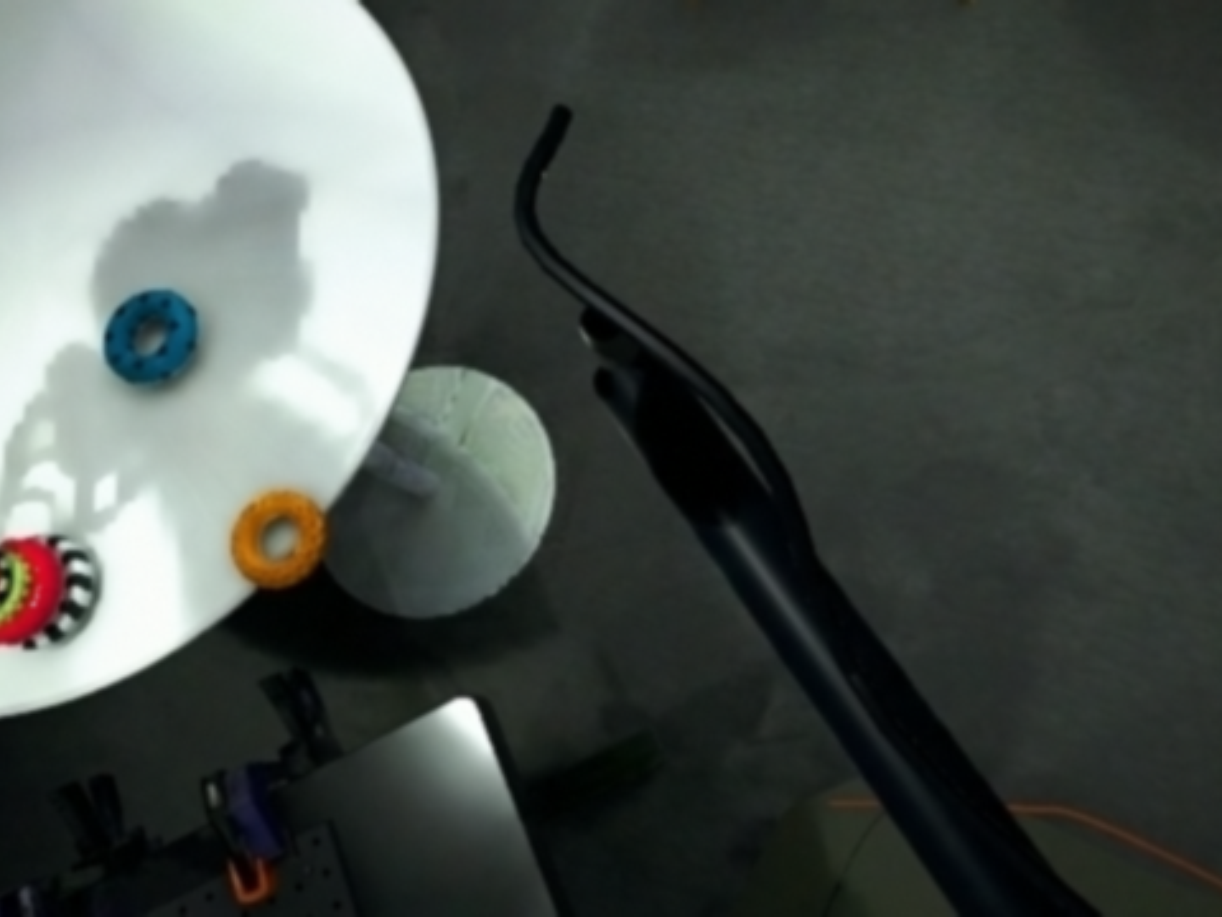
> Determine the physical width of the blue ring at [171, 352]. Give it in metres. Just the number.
0.092
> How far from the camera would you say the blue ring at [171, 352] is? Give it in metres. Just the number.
0.763
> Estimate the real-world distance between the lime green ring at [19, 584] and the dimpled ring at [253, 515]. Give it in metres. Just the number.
0.199
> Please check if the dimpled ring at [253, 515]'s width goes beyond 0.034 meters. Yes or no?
Yes
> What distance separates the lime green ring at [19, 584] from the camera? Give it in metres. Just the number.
0.681
